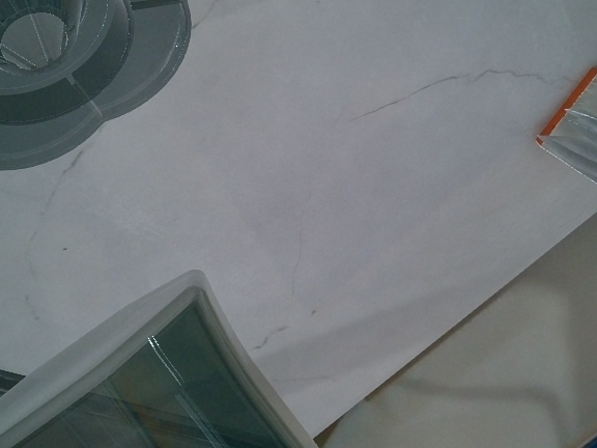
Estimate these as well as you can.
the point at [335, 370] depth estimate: 678 mm
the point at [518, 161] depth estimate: 584 mm
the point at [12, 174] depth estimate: 369 mm
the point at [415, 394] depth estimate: 794 mm
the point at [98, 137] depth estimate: 379 mm
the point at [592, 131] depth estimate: 550 mm
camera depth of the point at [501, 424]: 753 mm
